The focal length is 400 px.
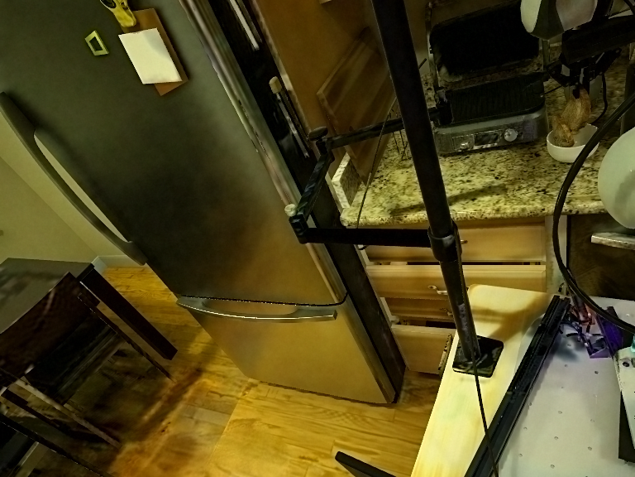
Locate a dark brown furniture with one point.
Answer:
(55, 339)

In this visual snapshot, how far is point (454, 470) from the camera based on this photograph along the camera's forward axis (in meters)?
0.592

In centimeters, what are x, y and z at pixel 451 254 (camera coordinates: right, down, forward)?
(18.1, 2.2, 54.4)

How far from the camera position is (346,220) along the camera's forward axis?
1.138 metres

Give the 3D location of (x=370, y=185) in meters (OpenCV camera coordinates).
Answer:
(0.161, -0.161, 1.215)

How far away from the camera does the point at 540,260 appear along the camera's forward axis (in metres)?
1.035

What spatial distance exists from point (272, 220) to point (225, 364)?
1.362m

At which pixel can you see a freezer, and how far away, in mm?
(255, 334), 1554 mm

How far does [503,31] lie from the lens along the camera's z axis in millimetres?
1128

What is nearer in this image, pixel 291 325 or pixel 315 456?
pixel 291 325

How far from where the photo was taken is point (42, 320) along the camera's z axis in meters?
1.619

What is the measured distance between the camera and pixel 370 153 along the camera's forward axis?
4.057ft

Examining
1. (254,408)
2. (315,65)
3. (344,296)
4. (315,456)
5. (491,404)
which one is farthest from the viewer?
(254,408)

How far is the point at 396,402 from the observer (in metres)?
1.637

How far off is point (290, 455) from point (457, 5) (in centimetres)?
174.3

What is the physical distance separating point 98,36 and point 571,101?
1.046 meters

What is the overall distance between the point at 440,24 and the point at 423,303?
2.766 feet

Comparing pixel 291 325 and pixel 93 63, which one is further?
pixel 291 325

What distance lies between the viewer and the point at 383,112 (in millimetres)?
1357
